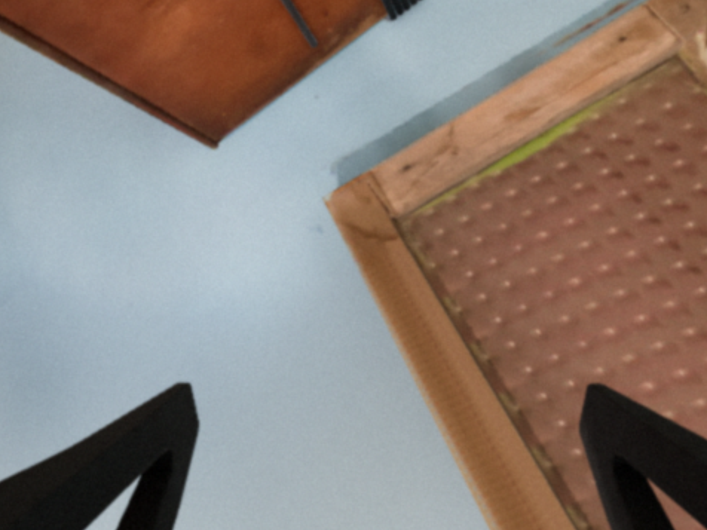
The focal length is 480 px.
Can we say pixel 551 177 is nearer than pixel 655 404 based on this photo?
No

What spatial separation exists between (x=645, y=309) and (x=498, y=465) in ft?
0.72

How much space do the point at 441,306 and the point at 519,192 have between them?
0.16m

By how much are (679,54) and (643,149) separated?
0.11 meters

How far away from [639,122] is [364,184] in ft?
1.03

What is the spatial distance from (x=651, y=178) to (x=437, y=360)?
302mm

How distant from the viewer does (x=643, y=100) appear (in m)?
0.53

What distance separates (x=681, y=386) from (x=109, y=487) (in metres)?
0.55

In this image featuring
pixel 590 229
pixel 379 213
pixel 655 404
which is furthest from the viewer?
pixel 379 213

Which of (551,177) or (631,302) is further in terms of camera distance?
(551,177)

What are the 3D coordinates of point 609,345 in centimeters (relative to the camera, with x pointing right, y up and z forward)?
(26.9, -8.0, 51.2)

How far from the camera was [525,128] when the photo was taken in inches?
21.61

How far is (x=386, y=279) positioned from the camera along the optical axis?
576mm

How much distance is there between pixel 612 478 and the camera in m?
0.10

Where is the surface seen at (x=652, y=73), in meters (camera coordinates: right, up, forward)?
(0.335, 0.216, 0.530)

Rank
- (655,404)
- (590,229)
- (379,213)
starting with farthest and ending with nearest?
(379,213), (590,229), (655,404)

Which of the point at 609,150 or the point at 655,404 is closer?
the point at 655,404

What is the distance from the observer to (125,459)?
0.09 metres

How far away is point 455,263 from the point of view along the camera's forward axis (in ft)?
1.90

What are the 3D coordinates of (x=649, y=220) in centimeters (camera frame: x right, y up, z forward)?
(31.5, 5.0, 51.3)

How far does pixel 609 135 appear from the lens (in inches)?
21.15

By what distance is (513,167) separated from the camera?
570 mm

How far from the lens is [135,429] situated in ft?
0.29
